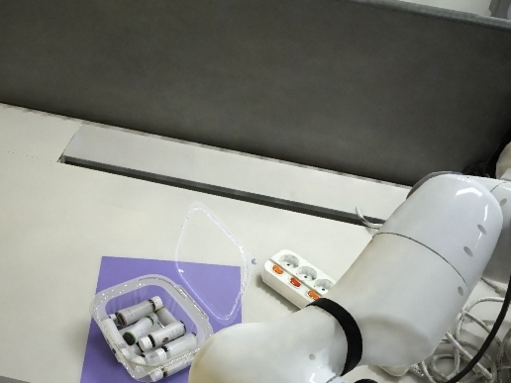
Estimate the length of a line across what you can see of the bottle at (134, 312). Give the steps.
Physical size: about 6.7 cm
Endpoints: (118, 321), (154, 303)
Apparent size = sqrt((154 - 118)^2 + (321 - 303)^2) = 40 px
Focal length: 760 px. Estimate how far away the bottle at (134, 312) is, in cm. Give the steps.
Distance from the camera = focal length * physical size / apparent size = 760 * 6.7 / 40 = 127.3 cm
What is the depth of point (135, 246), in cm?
145.5
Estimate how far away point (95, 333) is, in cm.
127.8
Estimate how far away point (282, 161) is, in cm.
172.4
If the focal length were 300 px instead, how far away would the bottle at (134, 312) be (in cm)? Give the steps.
Distance from the camera = focal length * physical size / apparent size = 300 * 6.7 / 40 = 50.2 cm
